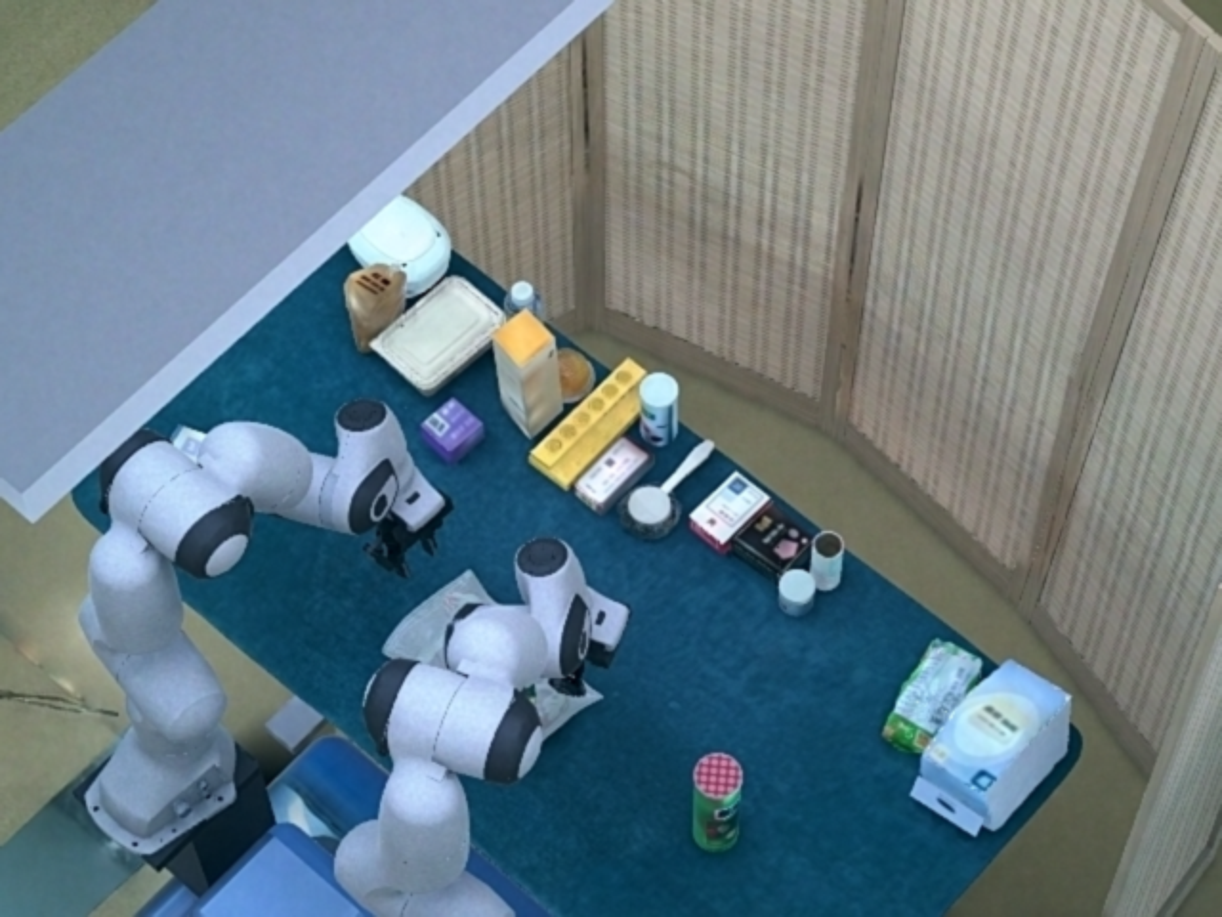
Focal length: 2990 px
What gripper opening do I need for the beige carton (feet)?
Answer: 0.3 ft.
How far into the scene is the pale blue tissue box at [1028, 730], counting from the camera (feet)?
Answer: 13.6 ft.
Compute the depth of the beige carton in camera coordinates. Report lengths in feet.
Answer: 14.3 ft.
